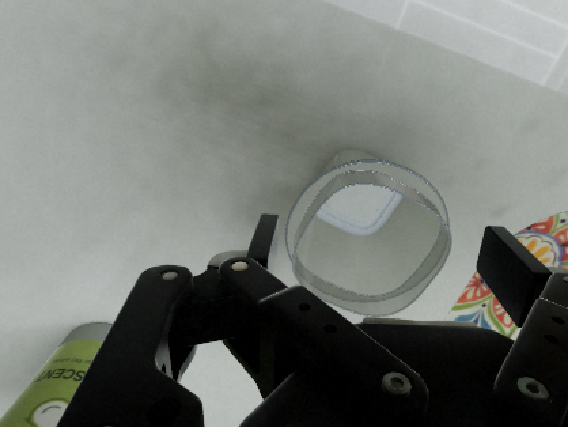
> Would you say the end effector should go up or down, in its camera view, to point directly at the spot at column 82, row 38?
Up.
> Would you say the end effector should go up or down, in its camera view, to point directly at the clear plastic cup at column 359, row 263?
Down.
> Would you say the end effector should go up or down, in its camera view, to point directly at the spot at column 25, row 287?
Down.
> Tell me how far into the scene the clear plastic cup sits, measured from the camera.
About 21.0 centimeters.
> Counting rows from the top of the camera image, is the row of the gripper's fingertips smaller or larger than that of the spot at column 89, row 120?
Larger.
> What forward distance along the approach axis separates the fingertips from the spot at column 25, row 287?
About 5.9 centimeters.
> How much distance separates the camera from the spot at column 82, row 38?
About 18.7 centimeters.
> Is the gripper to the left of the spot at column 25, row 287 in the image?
No.
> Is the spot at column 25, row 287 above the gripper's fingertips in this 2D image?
No.
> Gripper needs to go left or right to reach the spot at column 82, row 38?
Left.
